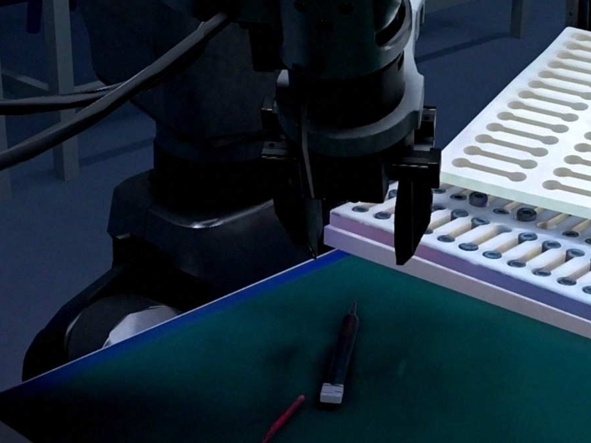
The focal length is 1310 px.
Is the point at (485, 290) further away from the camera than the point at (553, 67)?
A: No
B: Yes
A
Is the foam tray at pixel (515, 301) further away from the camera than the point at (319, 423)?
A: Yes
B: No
A
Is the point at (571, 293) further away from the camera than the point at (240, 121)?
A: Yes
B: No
B
